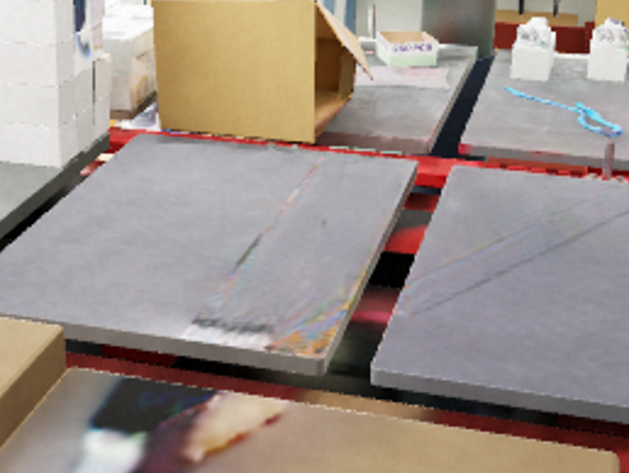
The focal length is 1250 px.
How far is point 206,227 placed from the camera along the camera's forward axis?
5.342ft

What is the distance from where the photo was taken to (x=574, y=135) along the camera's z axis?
6.734 feet

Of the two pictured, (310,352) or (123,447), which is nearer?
(123,447)

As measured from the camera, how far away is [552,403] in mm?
1268

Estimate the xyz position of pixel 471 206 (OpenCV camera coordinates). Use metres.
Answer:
(0.212, -0.042, 1.742)

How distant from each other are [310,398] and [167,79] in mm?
798

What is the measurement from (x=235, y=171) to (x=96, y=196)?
0.221 meters

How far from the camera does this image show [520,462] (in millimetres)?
1165

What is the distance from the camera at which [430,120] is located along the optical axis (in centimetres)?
210.0

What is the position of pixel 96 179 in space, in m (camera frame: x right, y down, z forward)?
(-0.314, -0.082, 1.785)

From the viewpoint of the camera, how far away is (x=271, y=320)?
1.386 metres

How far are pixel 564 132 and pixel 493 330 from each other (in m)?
0.752

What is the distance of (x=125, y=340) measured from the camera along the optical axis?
4.433 ft

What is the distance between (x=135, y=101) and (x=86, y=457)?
109.0cm

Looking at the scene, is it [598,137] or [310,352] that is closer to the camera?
[310,352]

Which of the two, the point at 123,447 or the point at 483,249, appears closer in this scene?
the point at 123,447

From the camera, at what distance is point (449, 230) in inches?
65.22
